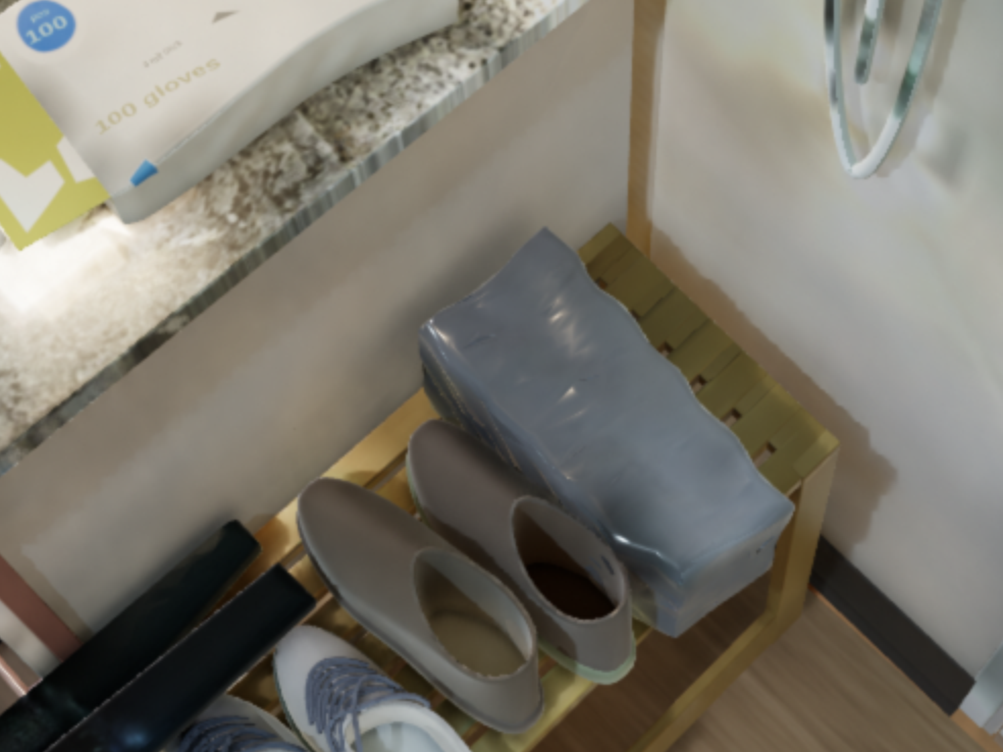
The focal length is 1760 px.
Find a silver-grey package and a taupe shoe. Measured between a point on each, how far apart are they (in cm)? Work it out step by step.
Silver-grey package: at (624, 443), depth ~ 123.0 cm
Taupe shoe: at (370, 549), depth ~ 123.7 cm
Offset in the image plane ~ 19.3 cm
Depth offset = 123.7 - 123.0 = 0.7 cm
Total distance = sqrt(offset in the image plane**2 + depth offset**2) = sqrt(19.3**2 + 0.7**2) = 19.3 cm
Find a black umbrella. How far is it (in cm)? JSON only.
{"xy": [157, 720], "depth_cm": 121.7}
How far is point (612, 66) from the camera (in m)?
1.278
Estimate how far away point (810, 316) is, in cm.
142.6
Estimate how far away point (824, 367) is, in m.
1.471
